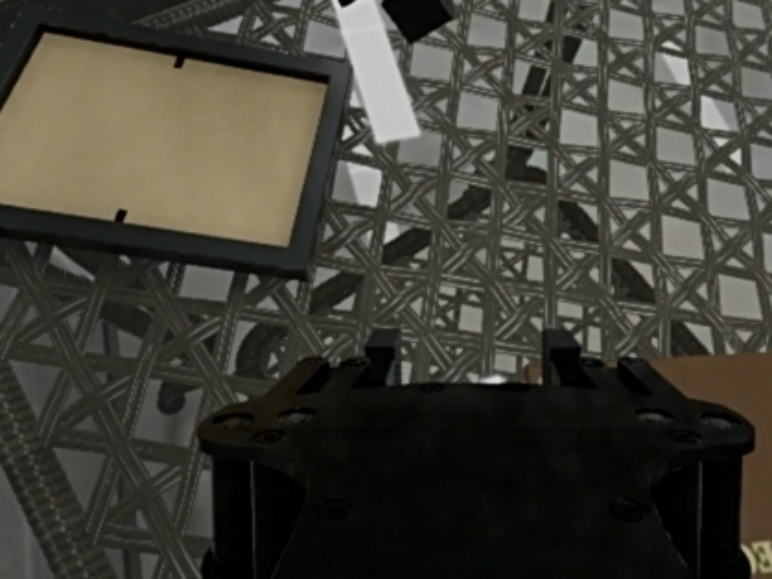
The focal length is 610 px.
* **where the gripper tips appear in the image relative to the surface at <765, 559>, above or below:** Above.
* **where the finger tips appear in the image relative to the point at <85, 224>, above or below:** Below.
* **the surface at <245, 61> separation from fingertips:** 20.3 cm.
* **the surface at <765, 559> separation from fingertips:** 13.0 cm.
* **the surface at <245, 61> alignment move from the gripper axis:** Left: 10.9 cm / up: 10.6 cm.
